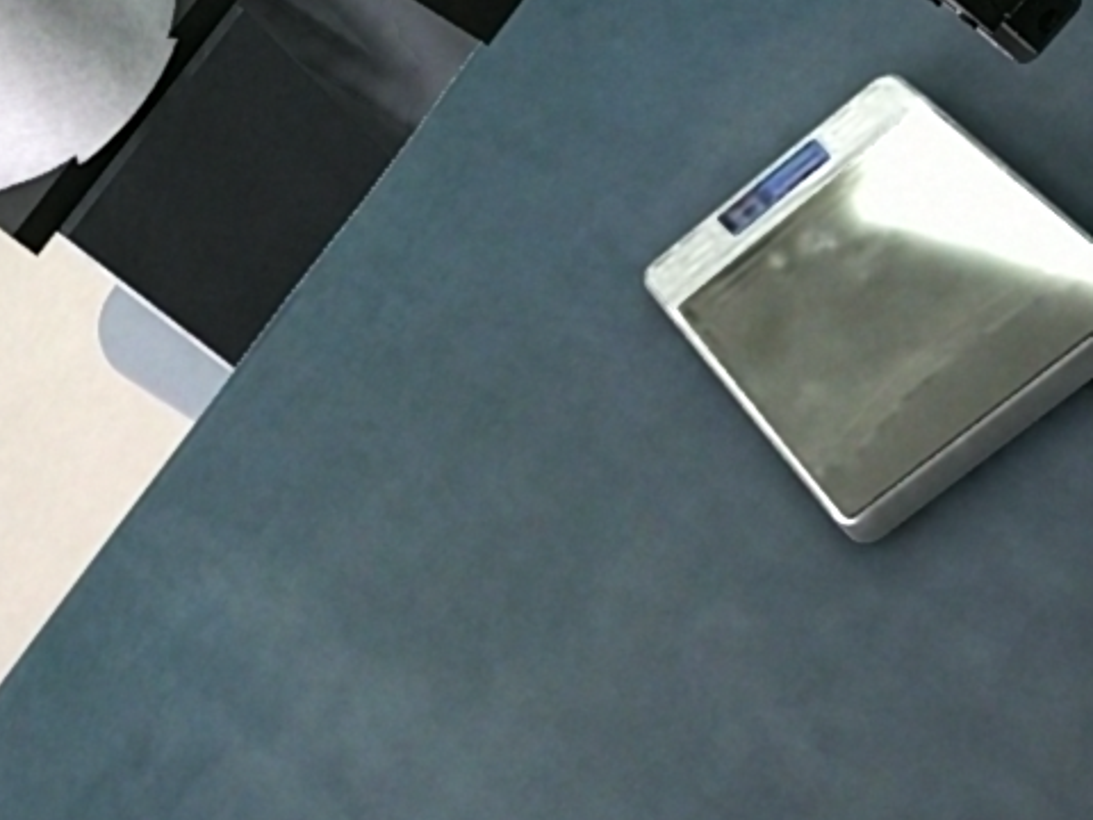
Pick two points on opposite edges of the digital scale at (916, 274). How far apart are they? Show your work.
Real size ≈ 10.4 cm
Edges: (751, 416), (1033, 187)
Apparent size = √((1033 − 751)² + (416 − 187)²) = 363 px
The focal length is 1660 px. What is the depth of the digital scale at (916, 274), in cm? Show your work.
Distance = focal length × real size / apparent size = 1660 × 10.4 / 363 = 47.6 cm
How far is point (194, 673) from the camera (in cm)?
59.1
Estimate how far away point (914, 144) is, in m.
0.509
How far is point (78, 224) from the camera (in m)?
0.787
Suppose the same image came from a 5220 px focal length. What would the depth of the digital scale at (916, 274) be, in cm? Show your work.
Distance = focal length × real size / apparent size = 5220 × 10.4 / 363 = 149.6 cm
